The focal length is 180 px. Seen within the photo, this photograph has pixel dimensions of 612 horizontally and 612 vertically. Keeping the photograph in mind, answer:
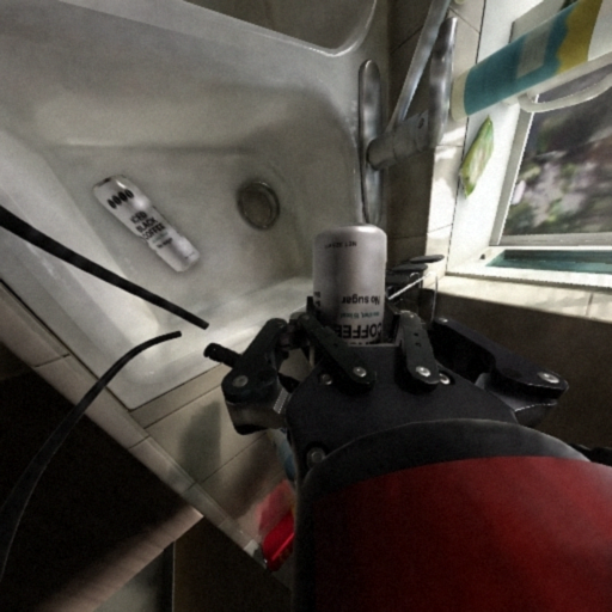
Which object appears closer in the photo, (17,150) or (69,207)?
(17,150)

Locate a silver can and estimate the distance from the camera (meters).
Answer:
(184,252), 0.335 meters

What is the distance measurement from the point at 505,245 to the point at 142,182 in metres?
0.972

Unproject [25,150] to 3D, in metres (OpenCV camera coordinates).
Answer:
(-0.343, -0.191, 0.216)

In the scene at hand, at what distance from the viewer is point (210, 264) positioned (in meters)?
0.416

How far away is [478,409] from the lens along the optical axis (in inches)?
2.48

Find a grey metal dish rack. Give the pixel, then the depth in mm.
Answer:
[421,297], 420 mm

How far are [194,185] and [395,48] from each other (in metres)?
0.431

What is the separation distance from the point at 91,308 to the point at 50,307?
26 millimetres

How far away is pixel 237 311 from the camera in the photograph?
0.384 metres

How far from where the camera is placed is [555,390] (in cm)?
6.6

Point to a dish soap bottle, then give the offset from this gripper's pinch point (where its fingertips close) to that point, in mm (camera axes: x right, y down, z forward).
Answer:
[501,77], offset (243, -324, 83)

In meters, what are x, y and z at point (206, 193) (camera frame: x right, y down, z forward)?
(-0.214, -0.242, 0.379)

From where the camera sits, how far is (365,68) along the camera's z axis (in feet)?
0.925

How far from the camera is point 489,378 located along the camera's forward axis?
0.080m

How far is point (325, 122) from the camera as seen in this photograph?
30.2 centimetres

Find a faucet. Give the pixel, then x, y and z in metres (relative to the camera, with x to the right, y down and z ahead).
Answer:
(378,158), at (0.128, -0.261, 0.313)

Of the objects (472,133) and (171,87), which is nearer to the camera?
(171,87)

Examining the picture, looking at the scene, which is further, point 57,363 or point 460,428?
point 57,363

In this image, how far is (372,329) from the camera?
126 mm

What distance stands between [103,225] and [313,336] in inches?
17.31

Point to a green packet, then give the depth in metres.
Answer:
[483,139], 0.353 metres
